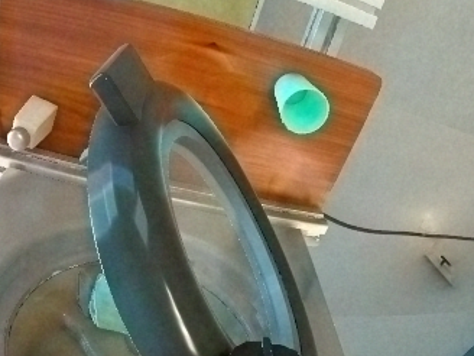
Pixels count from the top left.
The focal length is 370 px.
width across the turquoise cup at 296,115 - 69 mm
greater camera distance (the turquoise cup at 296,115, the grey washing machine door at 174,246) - the turquoise cup
